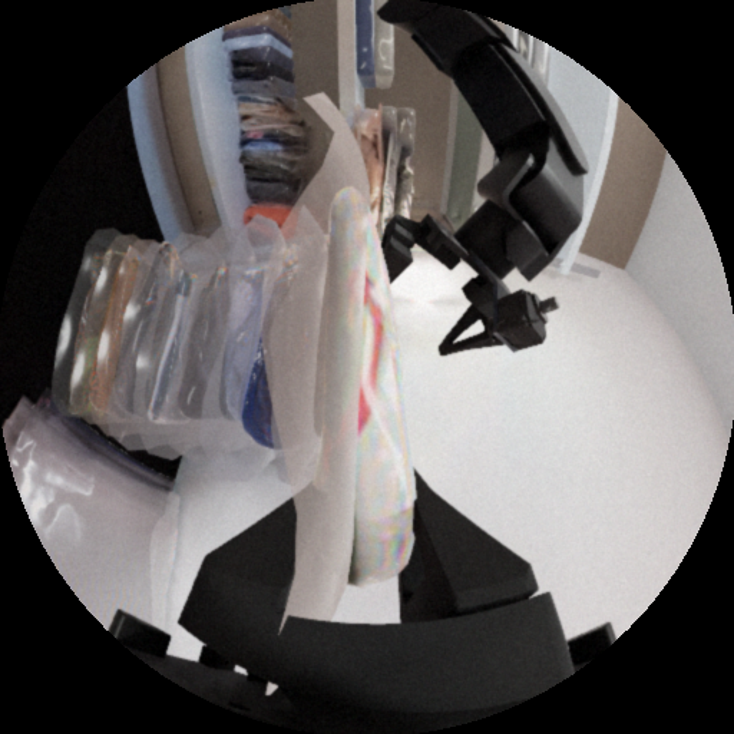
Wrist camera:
[request] 7 cm — is the bagged patterned garment at pixel <314, 382> closer than that to the camera? Write 1 for yes and 0 for no.
[reply] 1
[request] Would you say point <392, 112> or point <406, 572> is farther from the camera?
[reply] Point <392, 112> is more distant.
[request] Point <466, 244>: how much farther than point <387, 399>? No need to be exact.
[reply] The gap is 10 cm.
[request] Please report the distance between the lens and point <361, 139>. No need to be exact.
[reply] Approximately 44 cm.
[request] please estimate depth for point <363, 541>
No need to be exact.
[reply] I'd say 6 cm.
[request] Straight-line distance, the bagged patterned garment at pixel <314, 382> to point <387, 399>? No need to be exact.
[reply] They're about 3 cm apart.
[request] Give me the depth of point <389, 443>. No need to be exact.
[reply] Its depth is about 7 cm.
